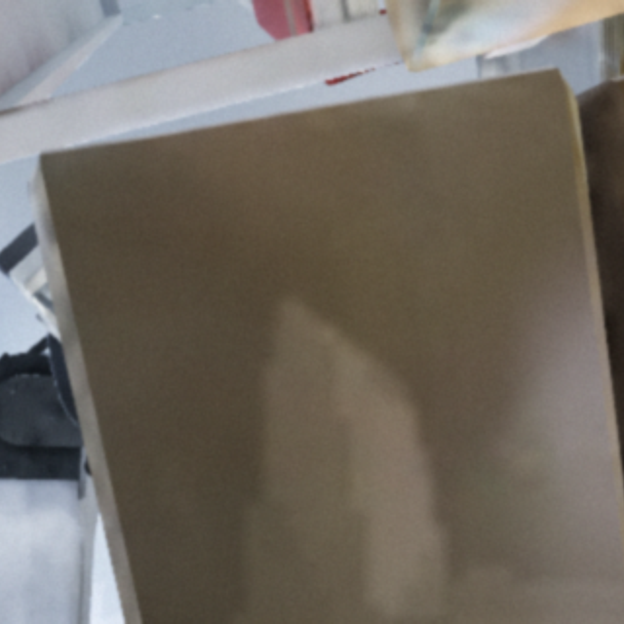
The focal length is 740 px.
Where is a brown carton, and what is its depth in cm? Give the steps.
Position in the image: (281, 279)
Edges: (76, 409), (605, 342)
Apparent size = sqrt((605 - 76)**2 + (409 - 342)**2) = 533 px
Real size ~ 6.0 cm
Distance from the camera = focal length * real size / apparent size = 740 * 6.0 / 533 = 8.3 cm
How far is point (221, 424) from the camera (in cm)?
8.2
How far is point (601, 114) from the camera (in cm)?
11.1
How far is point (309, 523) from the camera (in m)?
0.08
